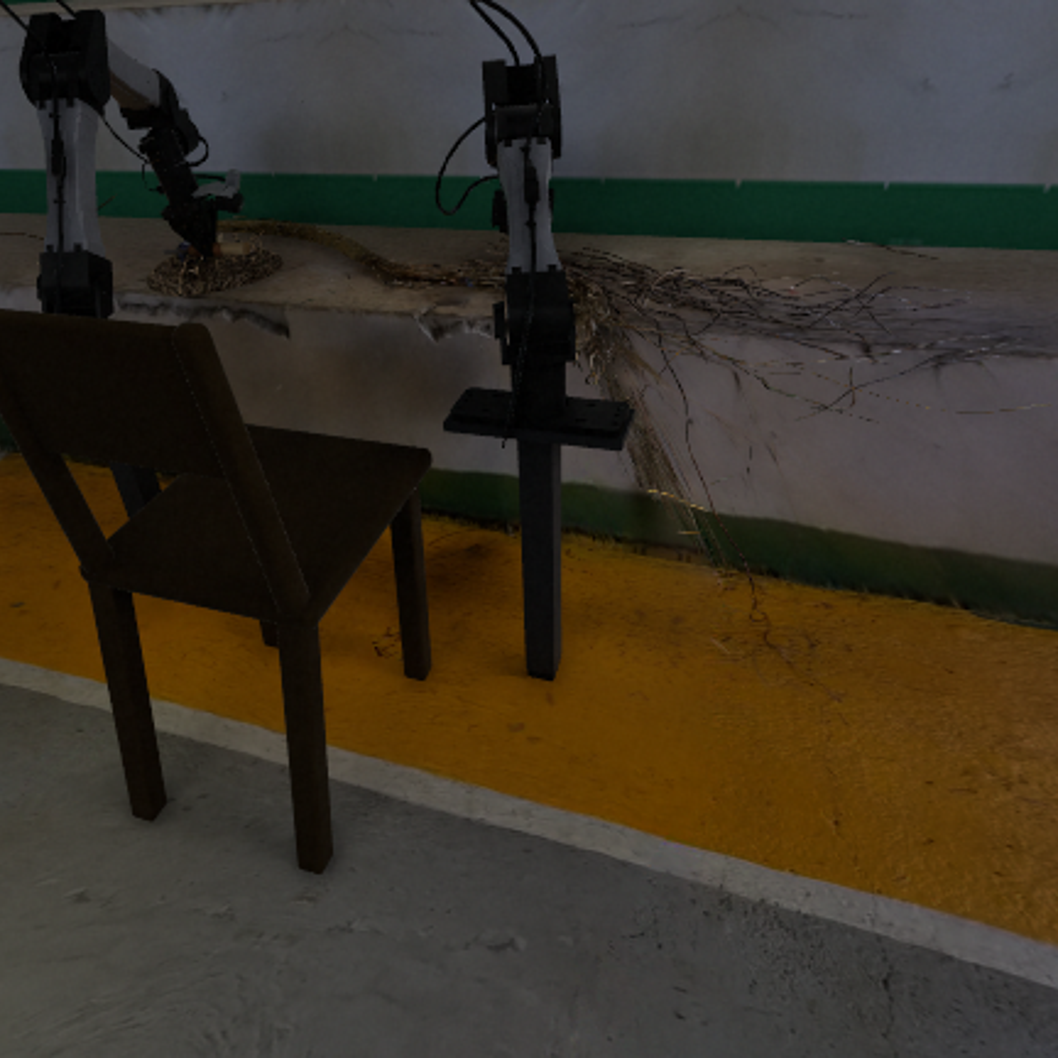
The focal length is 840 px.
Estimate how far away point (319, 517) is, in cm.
94.9
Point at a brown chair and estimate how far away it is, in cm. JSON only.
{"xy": [150, 400], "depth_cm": 69.2}
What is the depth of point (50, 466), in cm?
80.1
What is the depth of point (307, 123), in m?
1.639
